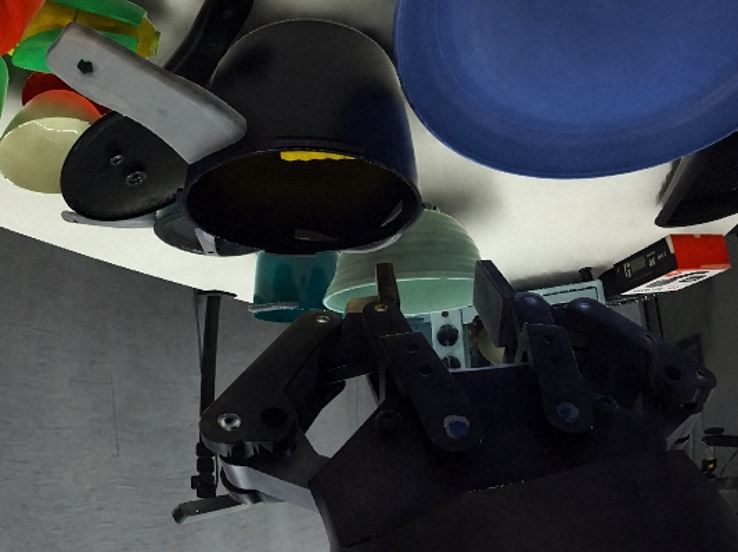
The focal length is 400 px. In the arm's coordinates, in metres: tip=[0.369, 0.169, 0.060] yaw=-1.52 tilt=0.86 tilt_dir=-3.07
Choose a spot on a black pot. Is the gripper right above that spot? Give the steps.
Black pot: pixel (355, 210)
Spot straight below the gripper: (409, 72)
Error right in the image ≈ -0.035 m
Error up in the image ≈ -0.052 m
Image right, in the arm's axes = (cos(yaw), sin(yaw)) = (cos(-1.52), sin(-1.52)) = (0.051, -0.999)
Image up, in the arm's axes = (-sin(yaw), cos(yaw)) = (0.999, 0.051)
Move = error right × image right + error up × image up = -0.035 × (0.051, -0.999) + (-0.052) × (0.999, 0.051) = (-0.054, 0.032) m
New position = tip + move = (0.369, 0.169) + (-0.054, 0.032) = (0.315, 0.201) m
Distance to move = √((-0.054)² + 0.032²) = 0.063 m
Lined up (within 0.02 m)? 0.063 ≥ 0.02, so no
